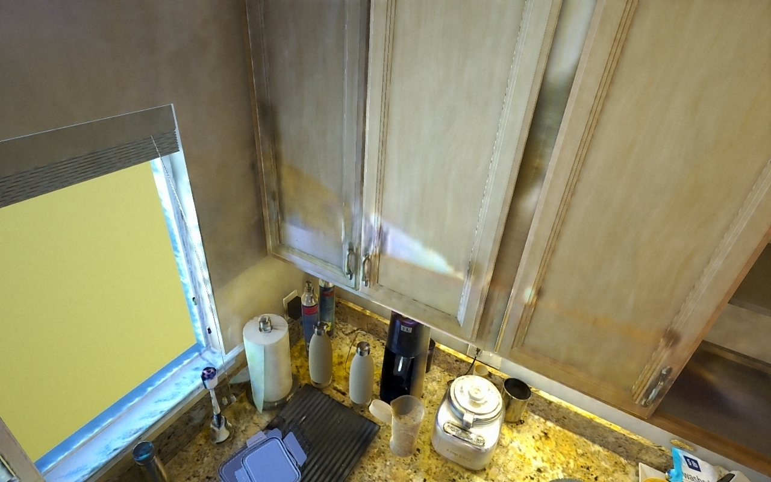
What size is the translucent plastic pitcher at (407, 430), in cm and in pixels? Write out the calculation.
Physical size ≈ 20.1 cm
Edge pixels: (407, 395), (407, 457)
Size in pixels = 457 - 395 = 62 px
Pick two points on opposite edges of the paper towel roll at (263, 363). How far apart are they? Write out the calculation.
Physical size ≈ 13.5 cm
Edge pixels: (248, 366), (290, 359)
Size in pixels = √((290 - 248)² + (366 - 359)²) = 43 px
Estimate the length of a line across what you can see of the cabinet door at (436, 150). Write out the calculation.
Physical size ≈ 34.8 cm
Edge pixels: (365, 132), (518, 171)
Size in pixels = √((518 - 365)² + (171 - 132)²) = 158 px
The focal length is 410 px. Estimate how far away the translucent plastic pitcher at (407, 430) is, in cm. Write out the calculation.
Distance from the camera = focal length × physical size / size in pixels = 410 × 20.1 / 62 = 132.9 cm
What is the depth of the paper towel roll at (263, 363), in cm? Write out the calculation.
Distance from the camera = focal length × physical size / size in pixels = 410 × 13.5 / 43 = 128.7 cm
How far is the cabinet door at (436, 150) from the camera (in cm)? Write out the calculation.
Distance from the camera = focal length × physical size / size in pixels = 410 × 34.8 / 158 = 90.3 cm
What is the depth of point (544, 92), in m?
0.735
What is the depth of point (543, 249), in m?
0.847
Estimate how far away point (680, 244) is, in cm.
72.3
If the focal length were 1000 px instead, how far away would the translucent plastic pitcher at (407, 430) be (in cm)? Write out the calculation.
Distance from the camera = focal length × physical size / size in pixels = 1000 × 20.1 / 62 = 324.2 cm
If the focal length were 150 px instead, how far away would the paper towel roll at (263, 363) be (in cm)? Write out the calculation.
Distance from the camera = focal length × physical size / size in pixels = 150 × 13.5 / 43 = 47.1 cm
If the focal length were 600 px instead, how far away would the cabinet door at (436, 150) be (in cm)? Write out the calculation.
Distance from the camera = focal length × physical size / size in pixels = 600 × 34.8 / 158 = 132.2 cm
